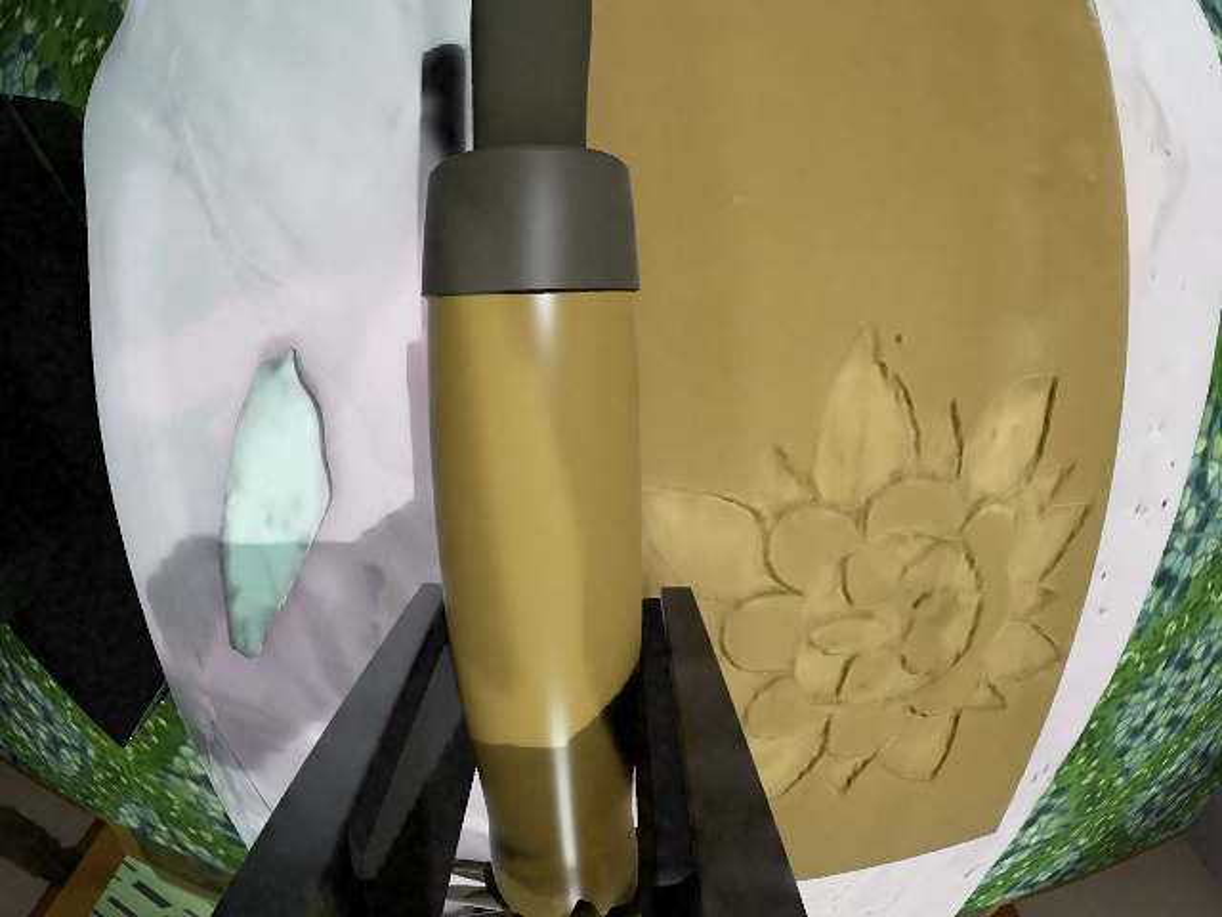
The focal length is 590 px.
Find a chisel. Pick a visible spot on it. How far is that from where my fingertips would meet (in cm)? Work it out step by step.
Where the fingertips would meet: at (556, 664), depth ≈ 7.7 cm
Chisel: at (520, 425), depth ≈ 4.8 cm
Ahead = object depth − fingertip depth = 4.8 − 7.7 = -2.9 cm
Right of the fingertips ≈ 0.0 cm
Down from the fingertips ≈ -3.1 cm
Distance = √(ahead² + right² + down²) = √((-2.9)² + 0.0² + (-3.1)²) = 4.2 cm
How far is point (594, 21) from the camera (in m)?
0.12
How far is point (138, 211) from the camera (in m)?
0.15
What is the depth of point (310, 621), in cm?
19.4
